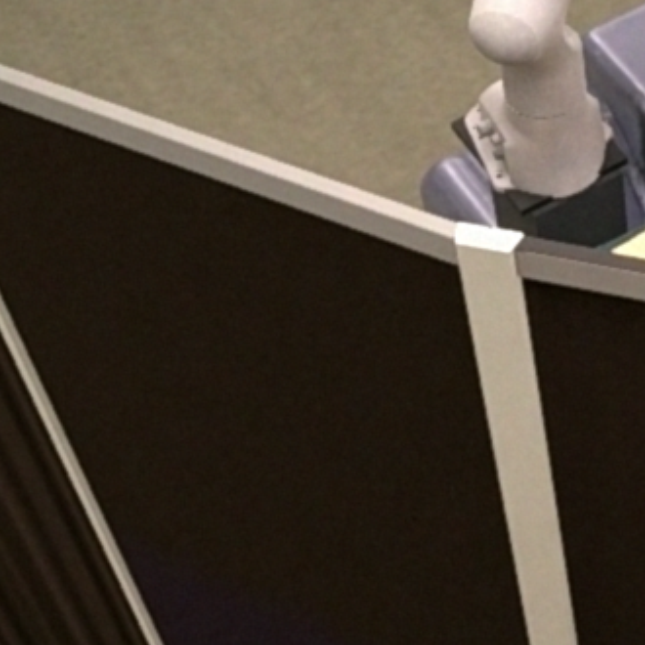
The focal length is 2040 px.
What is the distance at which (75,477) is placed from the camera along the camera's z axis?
2.13 metres

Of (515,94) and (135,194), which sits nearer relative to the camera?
(135,194)

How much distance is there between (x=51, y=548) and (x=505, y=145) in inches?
32.60

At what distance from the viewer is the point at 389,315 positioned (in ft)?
5.05

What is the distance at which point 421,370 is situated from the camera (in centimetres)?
157.5

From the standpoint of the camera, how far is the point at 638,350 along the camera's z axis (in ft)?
4.76

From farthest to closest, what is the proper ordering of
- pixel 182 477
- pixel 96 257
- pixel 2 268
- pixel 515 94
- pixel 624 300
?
pixel 515 94 → pixel 182 477 → pixel 2 268 → pixel 96 257 → pixel 624 300

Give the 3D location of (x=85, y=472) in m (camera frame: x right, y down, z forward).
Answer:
(-0.243, 0.153, 2.116)

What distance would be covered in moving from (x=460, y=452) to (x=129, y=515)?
59.5 cm

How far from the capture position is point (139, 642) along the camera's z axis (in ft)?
8.06

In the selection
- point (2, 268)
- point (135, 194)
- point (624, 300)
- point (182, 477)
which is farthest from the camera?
point (182, 477)

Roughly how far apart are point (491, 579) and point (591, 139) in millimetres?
1084

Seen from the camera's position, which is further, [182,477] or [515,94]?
[515,94]

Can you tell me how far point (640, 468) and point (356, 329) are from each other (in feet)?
0.80

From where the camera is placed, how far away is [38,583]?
2469mm

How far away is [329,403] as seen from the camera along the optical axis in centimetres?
170.4

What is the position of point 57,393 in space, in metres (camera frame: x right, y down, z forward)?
(-0.256, 0.069, 2.001)

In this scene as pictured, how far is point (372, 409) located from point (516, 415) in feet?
0.54

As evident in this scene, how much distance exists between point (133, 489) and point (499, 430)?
61.3cm

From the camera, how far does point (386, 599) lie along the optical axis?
6.383 feet

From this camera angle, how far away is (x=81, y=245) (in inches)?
68.20

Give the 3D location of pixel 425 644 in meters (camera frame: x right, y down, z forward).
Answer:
(0.099, 0.311, 1.973)

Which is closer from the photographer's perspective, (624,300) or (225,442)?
(624,300)
